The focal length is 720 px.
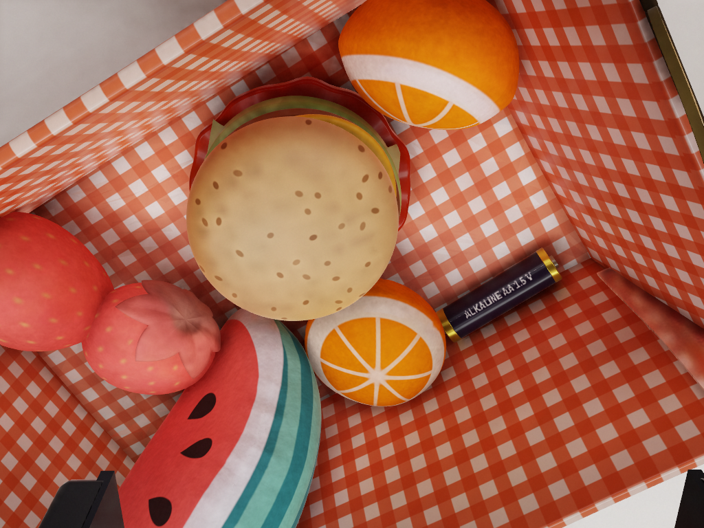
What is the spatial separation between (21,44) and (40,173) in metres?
0.08

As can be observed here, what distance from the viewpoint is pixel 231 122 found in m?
0.23

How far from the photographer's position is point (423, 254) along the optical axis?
11.11 inches

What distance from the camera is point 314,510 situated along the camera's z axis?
267 mm

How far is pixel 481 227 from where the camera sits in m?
0.28

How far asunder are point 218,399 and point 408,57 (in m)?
0.13

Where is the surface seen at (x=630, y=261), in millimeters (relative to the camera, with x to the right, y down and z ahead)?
(97, -1, 251)

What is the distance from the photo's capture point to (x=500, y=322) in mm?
284

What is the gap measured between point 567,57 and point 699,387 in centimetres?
11.1

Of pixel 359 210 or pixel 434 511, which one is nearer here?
pixel 359 210

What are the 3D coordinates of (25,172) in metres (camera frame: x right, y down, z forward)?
(-0.085, -0.024, 0.187)

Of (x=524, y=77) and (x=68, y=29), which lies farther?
(x=68, y=29)

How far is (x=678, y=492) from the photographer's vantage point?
13.62 inches

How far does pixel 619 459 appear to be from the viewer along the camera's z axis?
0.729 feet

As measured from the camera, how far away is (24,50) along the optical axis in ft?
0.84

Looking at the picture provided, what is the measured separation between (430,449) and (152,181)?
0.465 ft

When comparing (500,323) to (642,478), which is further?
(500,323)
